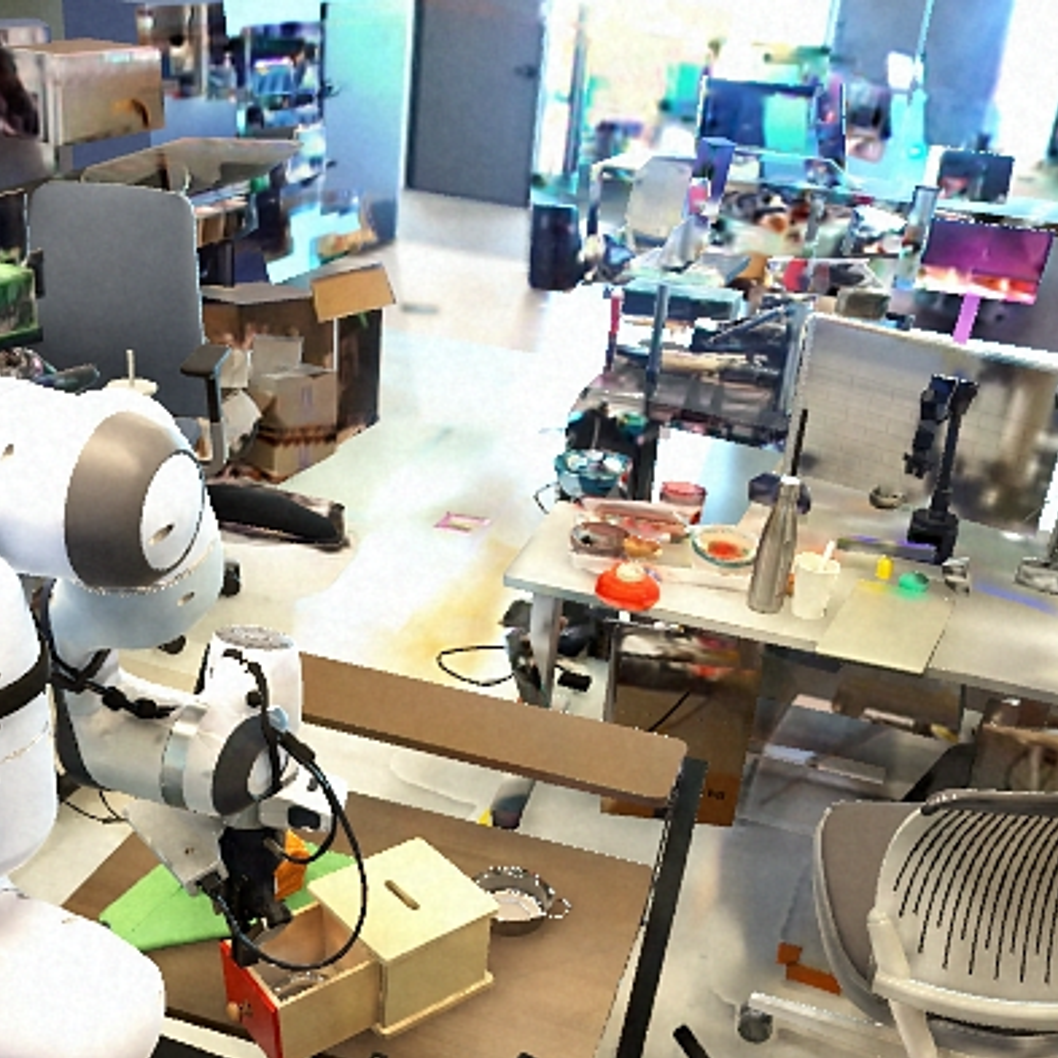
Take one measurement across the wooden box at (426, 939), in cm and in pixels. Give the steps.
Real span ≈ 18.8 cm
Edge pixels: (421, 1022), (433, 849)
Apparent span = sqrt((433 - 421)^2 + (1022 - 849)^2) = 173 px
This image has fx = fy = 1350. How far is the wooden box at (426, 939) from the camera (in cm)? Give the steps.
Depth = focal length * real span / apparent span = 1350 * 18.8 / 173 = 146.7 cm
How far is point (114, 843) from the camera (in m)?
2.79
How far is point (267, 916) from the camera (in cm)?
125.4
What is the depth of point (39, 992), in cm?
81.5
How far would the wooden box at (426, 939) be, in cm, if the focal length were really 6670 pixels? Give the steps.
Depth = focal length * real span / apparent span = 6670 * 18.8 / 173 = 724.8 cm
